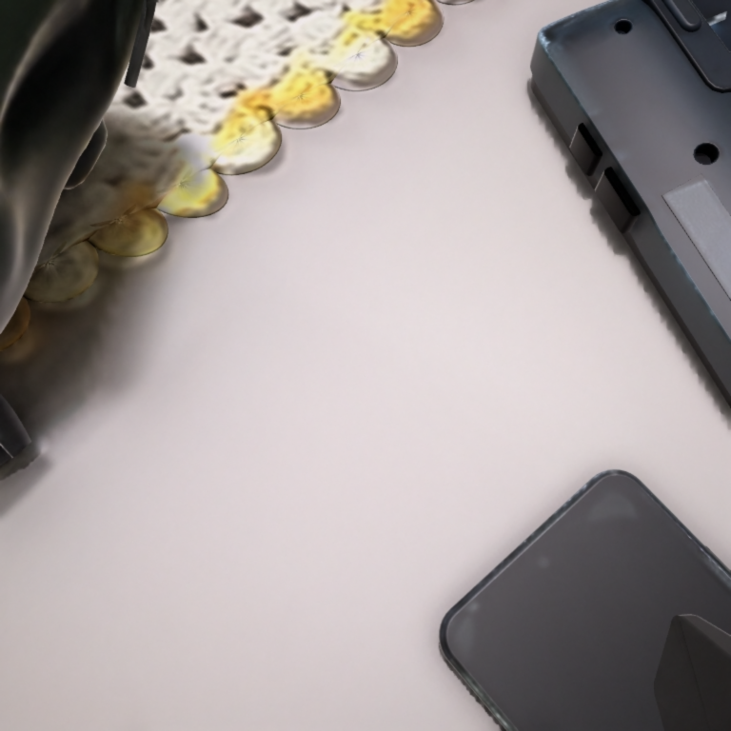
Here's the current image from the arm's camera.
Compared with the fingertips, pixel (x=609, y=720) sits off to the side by 7.9 centimeters right.
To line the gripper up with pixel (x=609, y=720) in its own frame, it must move 10.0 centimeters down.
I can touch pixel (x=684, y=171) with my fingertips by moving 11.5 centimeters right, 2.6 centimeters up and 15.9 centimeters forward.
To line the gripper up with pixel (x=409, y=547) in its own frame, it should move 2.9 centimeters right and 7.4 centimeters down.
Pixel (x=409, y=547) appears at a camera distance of 24.1 centimeters.
